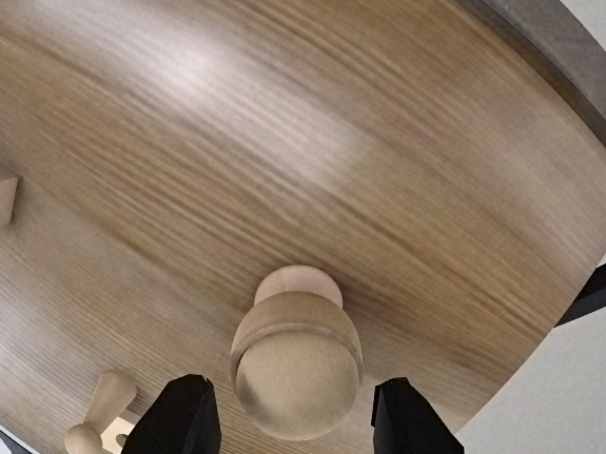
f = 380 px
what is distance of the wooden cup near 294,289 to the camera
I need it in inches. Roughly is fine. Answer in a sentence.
The distance between the lens and the wooden cup near 294,289 is 6 inches.
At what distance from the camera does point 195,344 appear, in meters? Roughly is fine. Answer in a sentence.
The estimated depth of point 195,344 from the camera is 0.19 meters.
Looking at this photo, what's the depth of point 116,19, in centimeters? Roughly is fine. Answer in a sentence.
From the viewpoint of this photo, point 116,19 is 14 centimeters away.
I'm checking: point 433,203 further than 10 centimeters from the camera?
Yep.
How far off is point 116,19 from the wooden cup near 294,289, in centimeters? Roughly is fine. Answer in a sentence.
The wooden cup near 294,289 and point 116,19 sit about 15 centimeters from each other.
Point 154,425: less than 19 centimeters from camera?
Yep.
